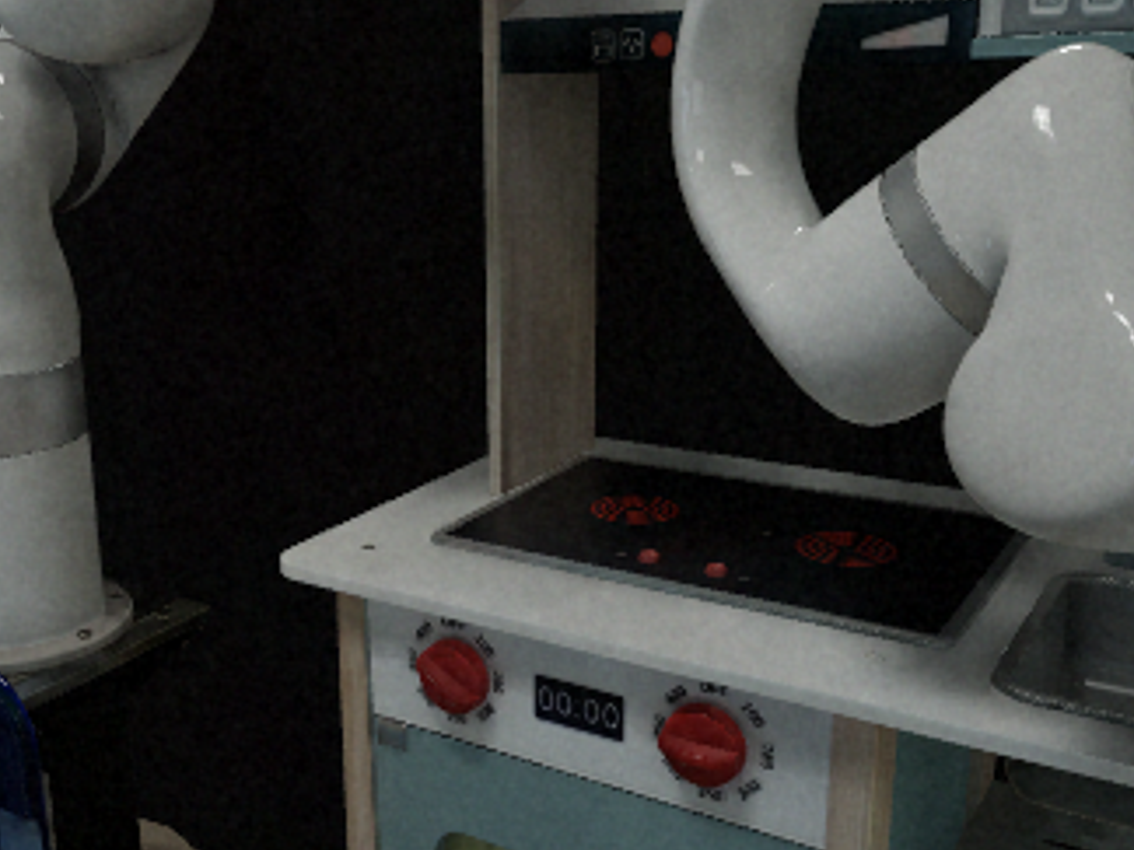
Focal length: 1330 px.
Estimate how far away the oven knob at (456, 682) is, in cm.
65.6
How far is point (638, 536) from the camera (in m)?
0.71
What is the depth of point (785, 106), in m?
0.50
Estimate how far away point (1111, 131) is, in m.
0.39
